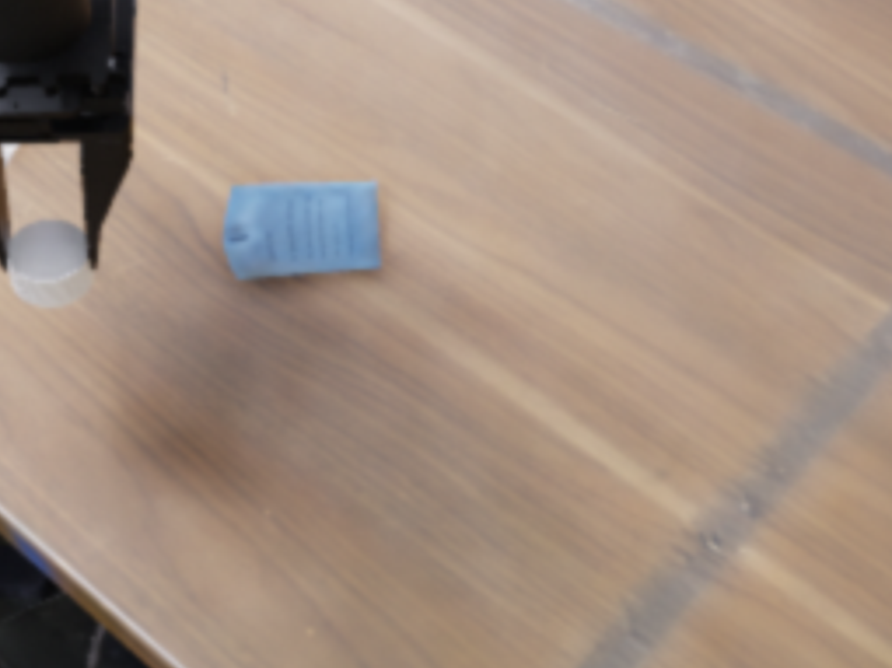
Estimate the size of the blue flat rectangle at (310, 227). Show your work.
Real size ≈ 8.1 cm
Endpoints: (224, 233), (377, 224)
Size in pixels = sqrt((377 - 224)^2 + (233 - 224)^2) = 153 px
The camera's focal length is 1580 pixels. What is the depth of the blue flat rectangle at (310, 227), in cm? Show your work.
Distance = focal length * real size / size in pixels = 1580 * 8.1 / 153 = 83.6 cm
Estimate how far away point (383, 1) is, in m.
0.949
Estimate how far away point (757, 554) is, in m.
0.728
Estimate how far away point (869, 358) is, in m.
0.795
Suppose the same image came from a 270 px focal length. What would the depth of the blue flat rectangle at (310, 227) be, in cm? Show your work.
Distance = focal length * real size / size in pixels = 270 * 8.1 / 153 = 14.3 cm
